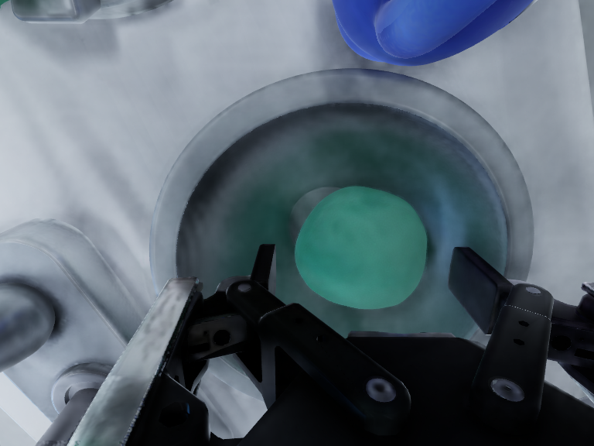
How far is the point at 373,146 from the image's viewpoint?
0.558ft

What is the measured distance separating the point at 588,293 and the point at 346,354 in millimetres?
87

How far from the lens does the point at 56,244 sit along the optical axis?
127 millimetres

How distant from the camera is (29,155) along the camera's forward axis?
129 mm

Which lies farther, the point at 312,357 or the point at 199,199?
the point at 199,199

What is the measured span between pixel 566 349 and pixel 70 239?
0.181 metres

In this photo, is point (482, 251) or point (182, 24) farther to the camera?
point (482, 251)

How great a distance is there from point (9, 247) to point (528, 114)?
197 millimetres

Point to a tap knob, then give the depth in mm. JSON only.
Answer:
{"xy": [22, 326], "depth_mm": 117}

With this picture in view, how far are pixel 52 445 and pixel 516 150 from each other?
20.2 cm

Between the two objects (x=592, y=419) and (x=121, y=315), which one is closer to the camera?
(x=592, y=419)

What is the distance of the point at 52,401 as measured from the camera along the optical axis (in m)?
0.143

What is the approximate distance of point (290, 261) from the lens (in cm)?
21.0

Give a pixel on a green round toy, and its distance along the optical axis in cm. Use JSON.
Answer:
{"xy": [332, 245], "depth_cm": 15.2}

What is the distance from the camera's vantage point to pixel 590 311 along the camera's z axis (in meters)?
0.101

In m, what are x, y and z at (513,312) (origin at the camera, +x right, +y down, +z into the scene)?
(0.060, 0.025, 0.092)

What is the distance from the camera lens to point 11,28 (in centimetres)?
11.4

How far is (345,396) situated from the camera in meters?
0.067

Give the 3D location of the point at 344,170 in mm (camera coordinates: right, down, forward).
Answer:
(27, -29, 189)
